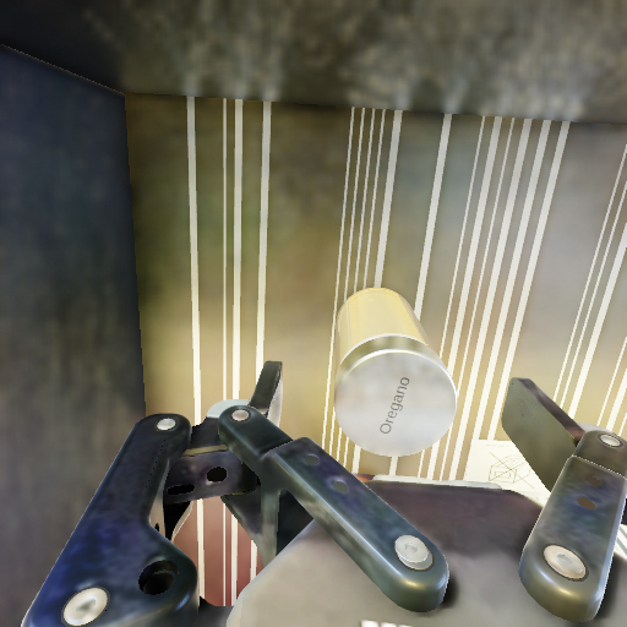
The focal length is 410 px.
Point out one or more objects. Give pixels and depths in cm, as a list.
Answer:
- jar (361, 306): 19.4 cm

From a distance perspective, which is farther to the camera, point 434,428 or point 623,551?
point 623,551

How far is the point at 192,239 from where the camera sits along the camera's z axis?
22.5 centimetres

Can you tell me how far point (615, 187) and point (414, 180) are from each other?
100 millimetres

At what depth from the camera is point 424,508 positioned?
85mm

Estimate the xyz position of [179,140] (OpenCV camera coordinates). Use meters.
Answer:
(-0.069, -0.089, 0.209)

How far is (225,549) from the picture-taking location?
0.293 meters

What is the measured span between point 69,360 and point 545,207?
0.240m

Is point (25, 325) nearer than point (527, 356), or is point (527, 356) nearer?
point (25, 325)

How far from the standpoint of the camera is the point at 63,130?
16.2 centimetres

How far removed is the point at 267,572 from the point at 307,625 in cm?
1.1

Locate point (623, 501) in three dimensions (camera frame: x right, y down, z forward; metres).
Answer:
(0.063, 0.038, 0.083)

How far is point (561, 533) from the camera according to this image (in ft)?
0.240

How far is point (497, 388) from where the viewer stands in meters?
0.241

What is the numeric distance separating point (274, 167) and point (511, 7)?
143mm

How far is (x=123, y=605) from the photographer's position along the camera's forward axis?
0.198 feet

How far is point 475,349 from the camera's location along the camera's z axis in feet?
0.770

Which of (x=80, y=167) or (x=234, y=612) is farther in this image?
(x=80, y=167)
